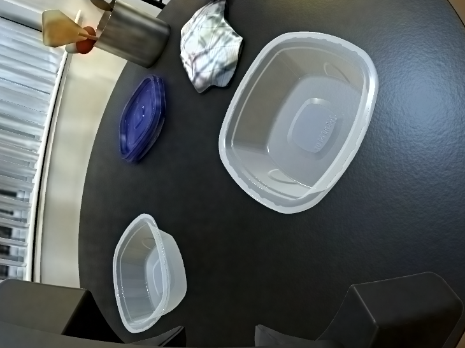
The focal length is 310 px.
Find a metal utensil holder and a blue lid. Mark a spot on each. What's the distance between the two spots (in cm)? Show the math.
Metal utensil holder: pixel (143, 32), depth ≈ 68.1 cm
Blue lid: pixel (146, 116), depth ≈ 66.4 cm
Gap across the image ≈ 20.6 cm
Depth gap = 68.1 − 66.4 = 1.7 cm
Distance = √(gap across the image² + depth gap²) = √(20.6² + 1.7²) = 20.7 cm
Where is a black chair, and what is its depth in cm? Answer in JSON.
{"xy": [151, 0], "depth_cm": 129.7}
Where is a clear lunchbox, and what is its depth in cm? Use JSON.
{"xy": [267, 125], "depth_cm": 38.6}
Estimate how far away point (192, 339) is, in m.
0.402
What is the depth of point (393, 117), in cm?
26.7
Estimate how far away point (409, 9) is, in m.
0.268
